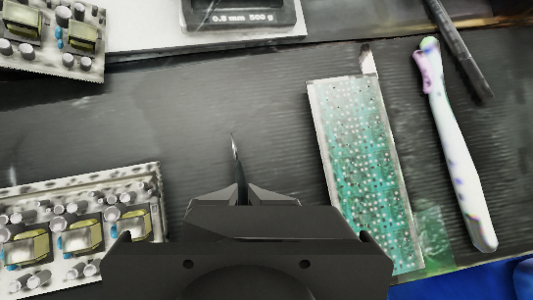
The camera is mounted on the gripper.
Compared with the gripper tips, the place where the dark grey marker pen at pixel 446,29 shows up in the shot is higher.
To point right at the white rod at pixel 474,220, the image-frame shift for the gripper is down.
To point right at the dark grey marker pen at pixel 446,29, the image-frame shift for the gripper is up.
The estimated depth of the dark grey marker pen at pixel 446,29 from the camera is 23.5 cm.
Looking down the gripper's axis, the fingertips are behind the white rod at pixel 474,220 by 1.1 cm.
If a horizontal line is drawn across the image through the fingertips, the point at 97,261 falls below it.
